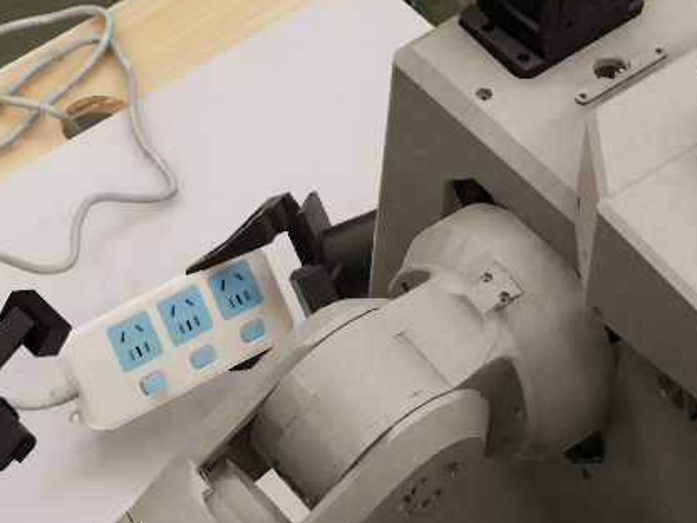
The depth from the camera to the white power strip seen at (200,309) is 4.2 m.
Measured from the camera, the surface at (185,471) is 3.5 m away.
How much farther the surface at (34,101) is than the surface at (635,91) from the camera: 1.0 m.
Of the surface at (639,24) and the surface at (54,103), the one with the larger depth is the surface at (54,103).
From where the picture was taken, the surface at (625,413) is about 3.5 m away.
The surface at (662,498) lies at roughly 3.5 m from the camera.
